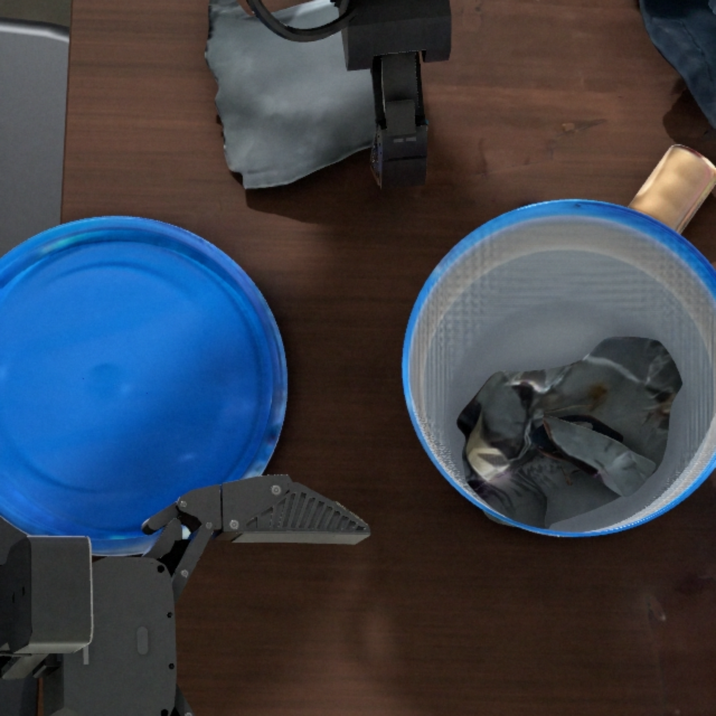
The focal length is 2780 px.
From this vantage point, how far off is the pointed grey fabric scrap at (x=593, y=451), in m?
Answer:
It's about 1.51 metres away.
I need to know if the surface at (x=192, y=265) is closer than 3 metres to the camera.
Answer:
yes
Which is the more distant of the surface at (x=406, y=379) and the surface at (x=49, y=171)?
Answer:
I think the surface at (x=49, y=171).
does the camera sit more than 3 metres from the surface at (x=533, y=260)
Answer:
no
